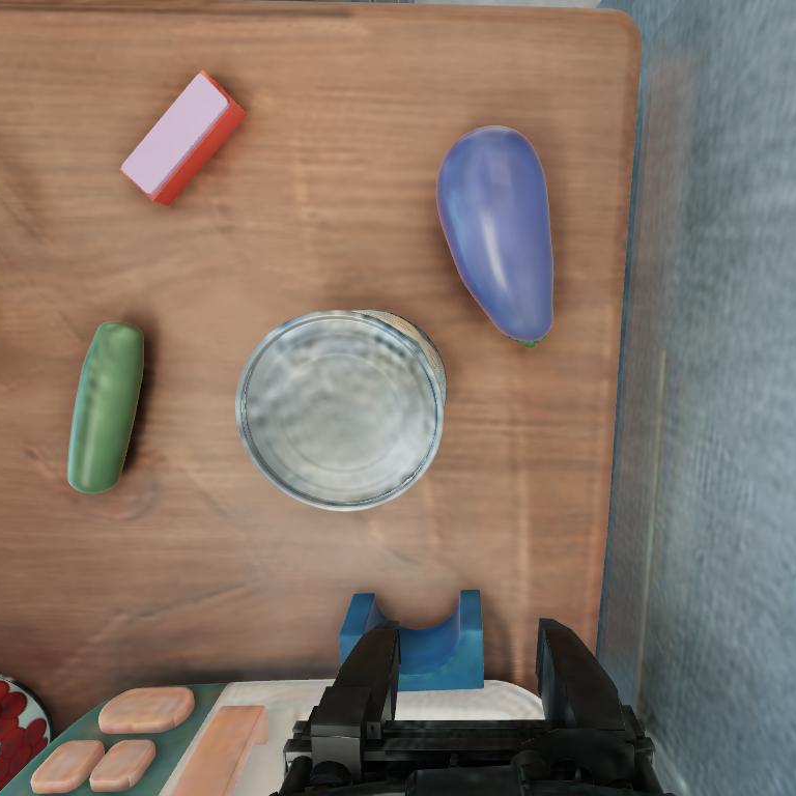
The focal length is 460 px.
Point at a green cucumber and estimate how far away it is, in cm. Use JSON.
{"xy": [87, 453], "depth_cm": 18.2}
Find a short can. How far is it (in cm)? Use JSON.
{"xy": [375, 392], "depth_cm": 14.7}
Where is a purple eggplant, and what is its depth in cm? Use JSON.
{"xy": [491, 214], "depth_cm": 14.8}
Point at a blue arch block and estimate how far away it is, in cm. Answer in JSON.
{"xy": [430, 657], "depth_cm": 20.3}
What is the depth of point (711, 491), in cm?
20.2
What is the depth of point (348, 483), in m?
0.15
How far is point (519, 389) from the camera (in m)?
0.20
